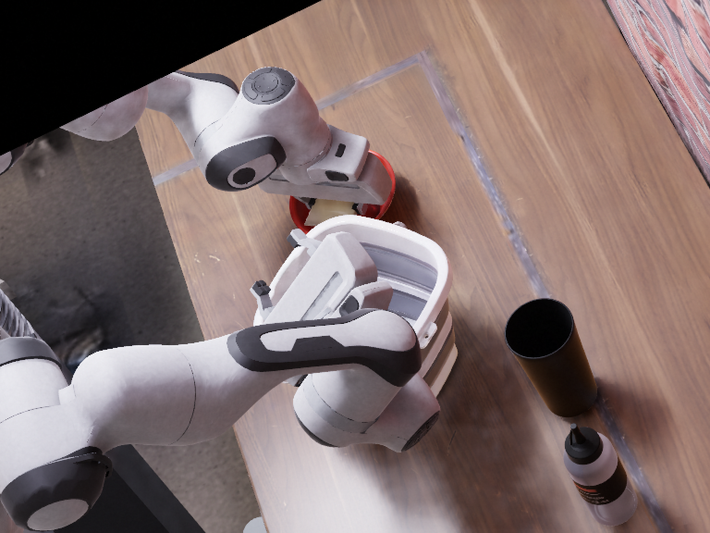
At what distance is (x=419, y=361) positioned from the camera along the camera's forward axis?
8.023 ft

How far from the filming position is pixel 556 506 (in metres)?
2.71

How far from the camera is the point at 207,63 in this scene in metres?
3.36

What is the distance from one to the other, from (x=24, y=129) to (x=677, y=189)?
6.193 feet

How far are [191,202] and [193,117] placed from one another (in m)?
0.36

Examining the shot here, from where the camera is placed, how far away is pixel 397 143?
3.14 metres

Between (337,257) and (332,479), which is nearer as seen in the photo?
(337,257)

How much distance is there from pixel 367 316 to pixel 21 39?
4.381 ft

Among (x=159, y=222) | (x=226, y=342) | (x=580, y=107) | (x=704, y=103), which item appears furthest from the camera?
(x=159, y=222)

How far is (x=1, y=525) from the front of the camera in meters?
2.36

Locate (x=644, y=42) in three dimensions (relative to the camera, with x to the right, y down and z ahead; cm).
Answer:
(38.4, -29.7, 280.4)

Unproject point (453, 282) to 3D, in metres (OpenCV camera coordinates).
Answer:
(0.138, 0.023, 2.960)

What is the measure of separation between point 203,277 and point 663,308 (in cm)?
70.1

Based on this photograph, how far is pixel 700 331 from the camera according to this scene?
2781 mm

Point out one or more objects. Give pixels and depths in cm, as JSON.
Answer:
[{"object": "black cup", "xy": [567, 386], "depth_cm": 270.4}, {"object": "squeeze bottle", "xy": [610, 493], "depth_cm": 259.7}]

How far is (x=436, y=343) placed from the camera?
109.68 inches

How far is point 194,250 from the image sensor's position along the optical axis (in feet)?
10.34

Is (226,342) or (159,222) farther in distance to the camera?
(159,222)
